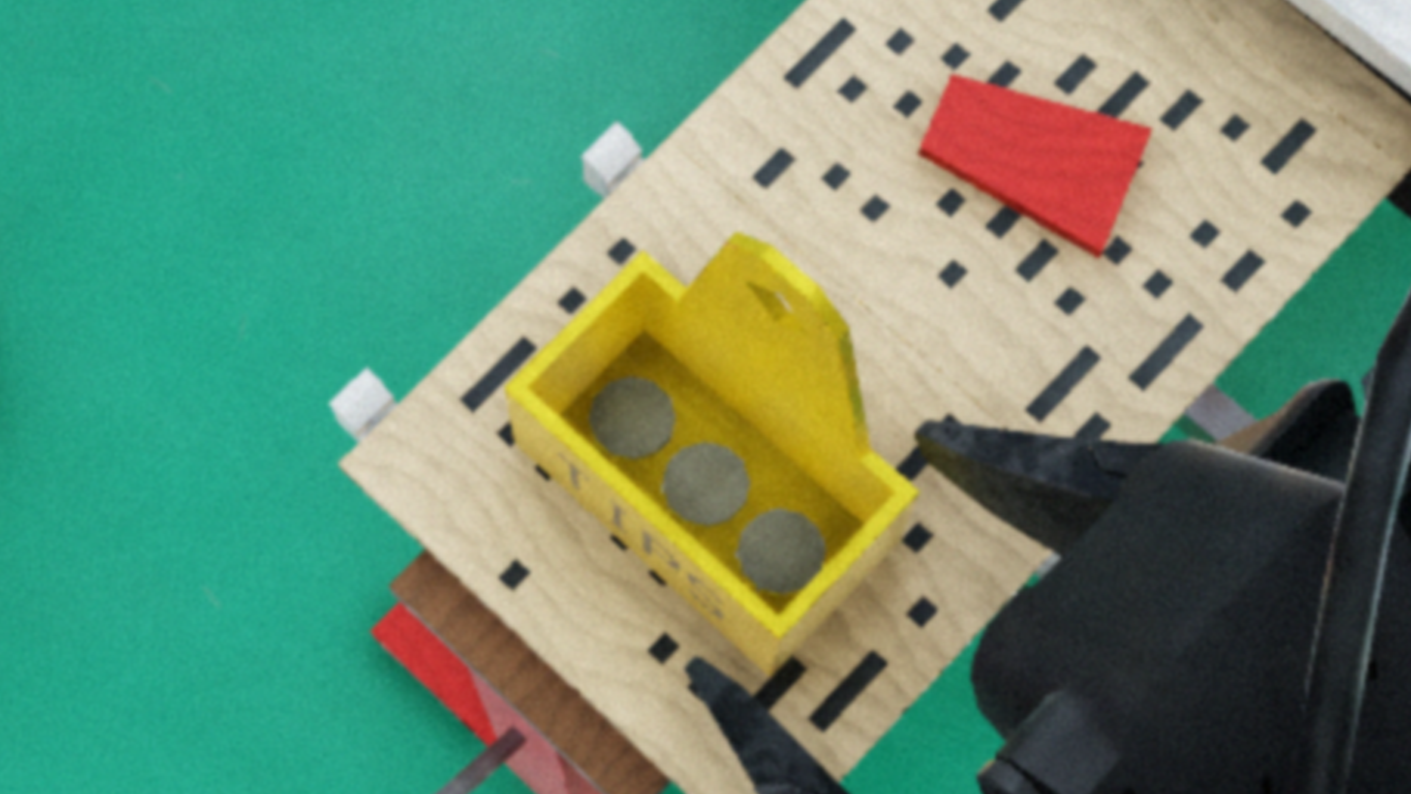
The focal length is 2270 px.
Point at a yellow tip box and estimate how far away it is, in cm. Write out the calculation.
Location: (730, 339)
Edge pixels: (595, 296), (877, 563)
Size in the image = √((877 - 595)² + (563 - 296)²) = 388 px
Physical size ≈ 6.9 cm
Distance = focal length · physical size / size in the image = 2270 · 6.9 / 388 = 40.4 cm
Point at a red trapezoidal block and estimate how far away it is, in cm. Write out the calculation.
Location: (1099, 165)
Edge pixels: (933, 114), (1125, 192)
Size in the image = √((1125 - 933)² + (192 - 114)²) = 207 px
Physical size ≈ 4.0 cm
Distance = focal length · physical size / size in the image = 2270 · 4.0 / 207 = 43.9 cm
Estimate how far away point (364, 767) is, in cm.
56.4
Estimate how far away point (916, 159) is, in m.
0.44
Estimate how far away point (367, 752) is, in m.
0.56
